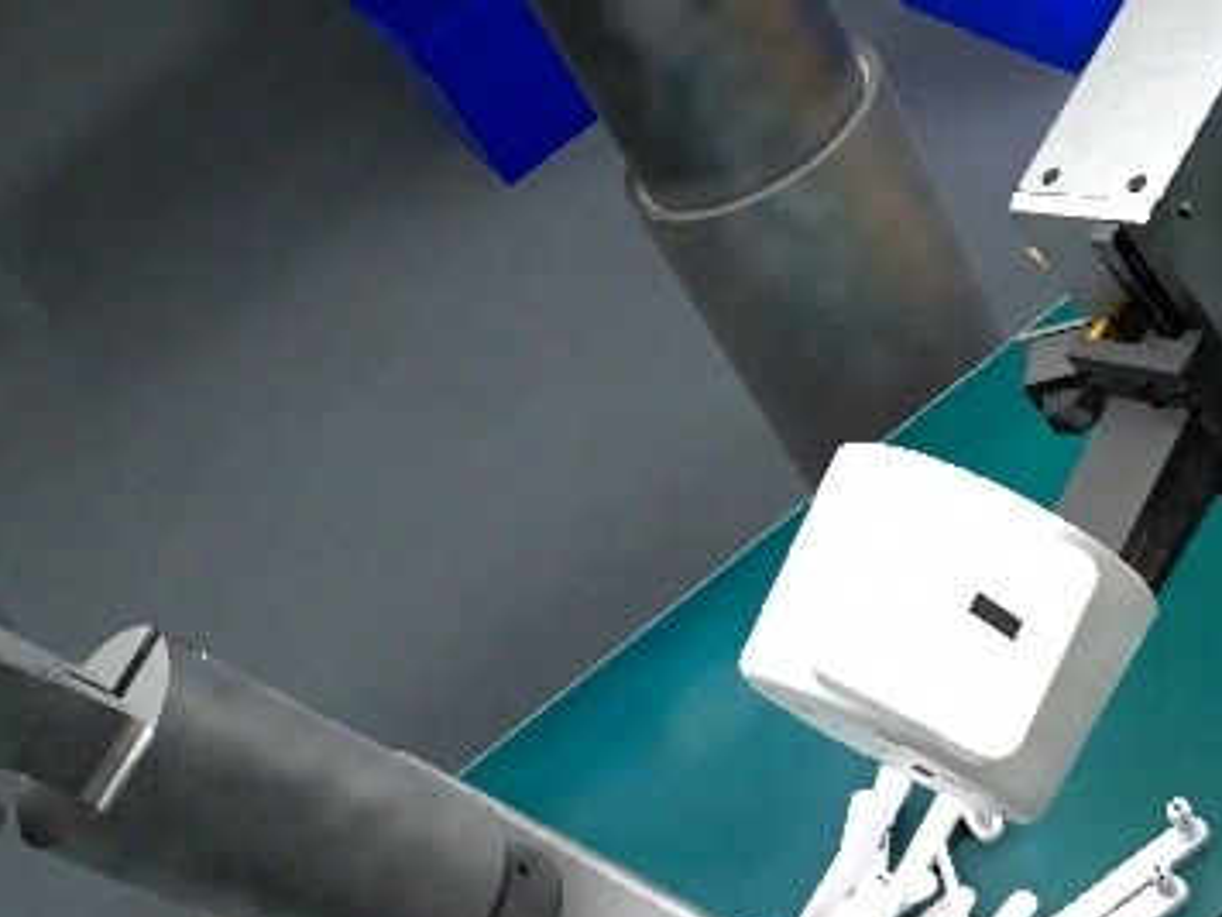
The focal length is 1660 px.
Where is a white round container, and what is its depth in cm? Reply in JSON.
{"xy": [1004, 692], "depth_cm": 34.9}
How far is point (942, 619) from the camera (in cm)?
35.3
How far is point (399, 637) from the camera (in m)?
2.253
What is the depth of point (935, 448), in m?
0.897
